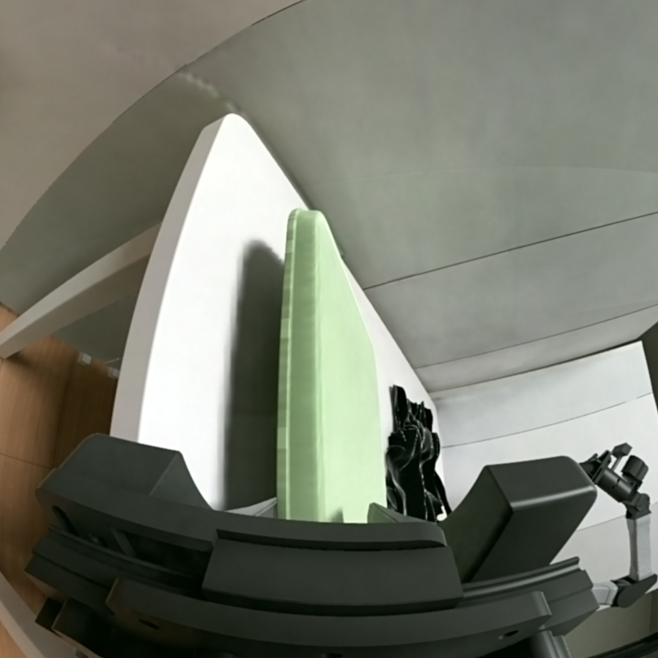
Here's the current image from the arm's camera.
> Quick one: the spot at pixel (134,125) nearer the lens than the green tray at pixel (314,465)? Reply YES or NO.
NO
> Can you tell if the spot at pixel (377,418) is more than 20 centimetres away from the camera? Reply YES or NO.
YES
> Report the depth value at the spot at pixel (49,58).
18.3 centimetres
